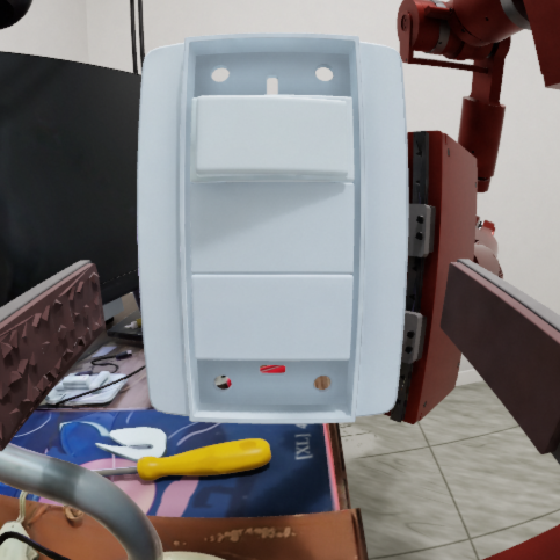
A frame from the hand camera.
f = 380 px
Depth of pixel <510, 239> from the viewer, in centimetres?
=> Roughly 142.5 cm.
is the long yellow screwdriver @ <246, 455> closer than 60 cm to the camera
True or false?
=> true
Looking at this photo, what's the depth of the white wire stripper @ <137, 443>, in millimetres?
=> Maybe 300 mm.
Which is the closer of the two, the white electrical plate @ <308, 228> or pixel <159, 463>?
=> the white electrical plate @ <308, 228>
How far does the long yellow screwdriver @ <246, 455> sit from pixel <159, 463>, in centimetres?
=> 6.8 cm or so.
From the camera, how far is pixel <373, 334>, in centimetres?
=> Pixel <373, 334> sits about 10.6 cm away.
